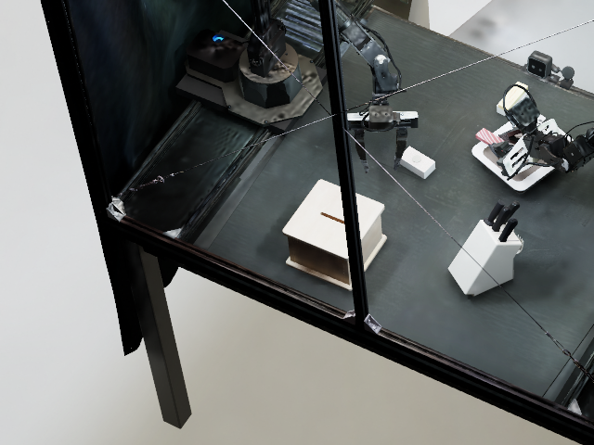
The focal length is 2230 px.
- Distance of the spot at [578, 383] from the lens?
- 13.8 feet
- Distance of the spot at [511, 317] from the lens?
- 14.2 feet
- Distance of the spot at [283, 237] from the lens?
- 14.7 feet
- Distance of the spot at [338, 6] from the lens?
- 14.4 feet
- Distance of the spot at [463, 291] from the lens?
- 14.3 feet
